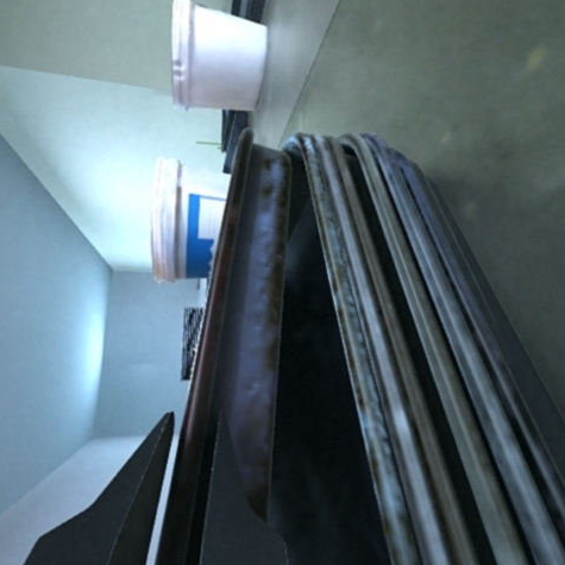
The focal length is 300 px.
The plain white bucket at pixel <201, 71> appears at a camera distance of 23.1 inches.
When pixel <465, 487> and pixel <453, 49> are compared by distance to the camera, the closer is pixel <465, 487>.
Looking through the camera, the dark tray at pixel <527, 494> is about 3.5 inches away.
The scene depth at pixel <556, 394> is 4.9 inches.
The distance between the lens and pixel <314, 396> is 7.3 inches.
